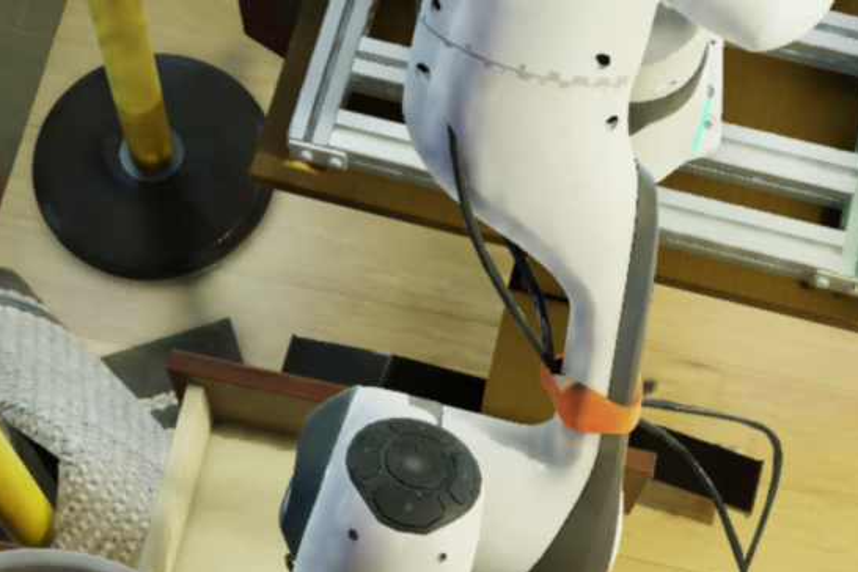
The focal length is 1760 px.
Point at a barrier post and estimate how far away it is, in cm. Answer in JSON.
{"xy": [126, 137], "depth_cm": 235.1}
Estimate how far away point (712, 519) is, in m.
2.312
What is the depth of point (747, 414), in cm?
235.7
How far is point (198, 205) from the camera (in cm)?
242.9
